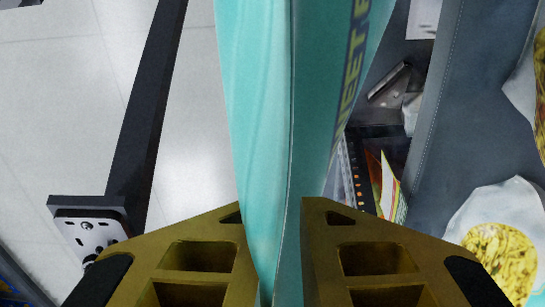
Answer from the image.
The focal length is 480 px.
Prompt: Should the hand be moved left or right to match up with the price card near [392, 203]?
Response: Right

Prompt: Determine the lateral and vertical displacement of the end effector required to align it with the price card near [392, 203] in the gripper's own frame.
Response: Right 12.1 cm and down 29.2 cm

